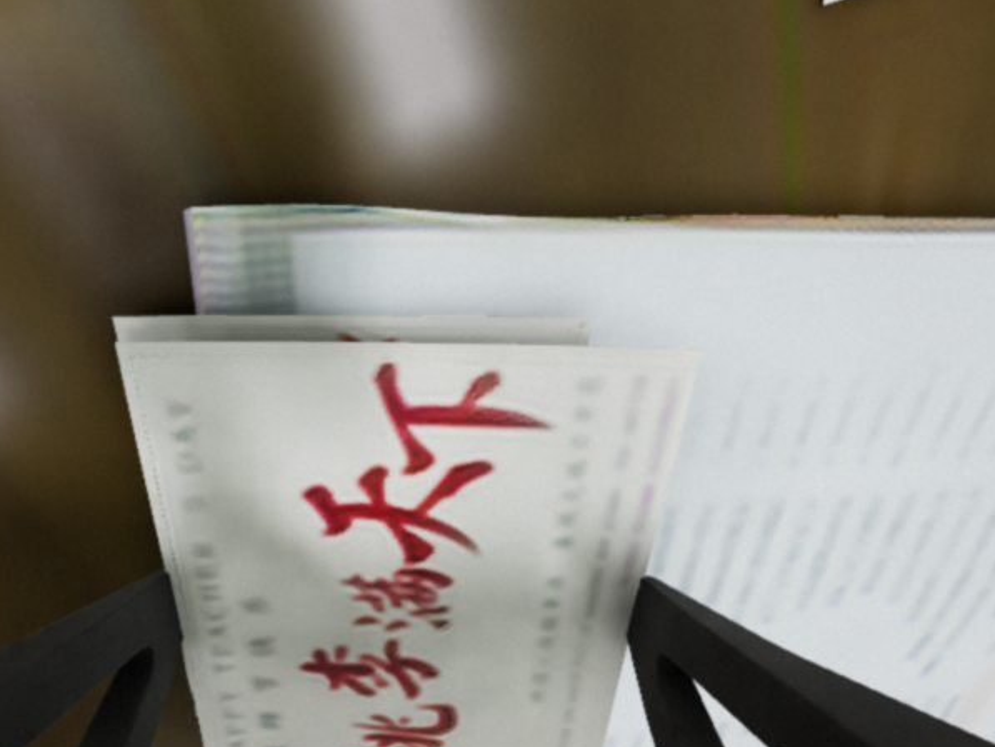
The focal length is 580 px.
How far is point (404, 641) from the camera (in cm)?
11.8
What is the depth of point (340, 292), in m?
0.112
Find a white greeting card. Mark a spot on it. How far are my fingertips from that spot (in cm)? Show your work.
Where the fingertips would meet: at (406, 597), depth ≈ 11.6 cm
White greeting card: at (467, 516), depth ≈ 10.5 cm
Forward = object depth - fingertip depth = 10.5 - 11.6 = -1.1 cm
Right of the fingertips ≈ 1.1 cm
Down from the fingertips ≈ -1.7 cm
Straight-line distance = √(forward² + right² + down²) = √((-1.1)² + 1.1² + (-1.7)²) = 2.3 cm
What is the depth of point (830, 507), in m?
0.156
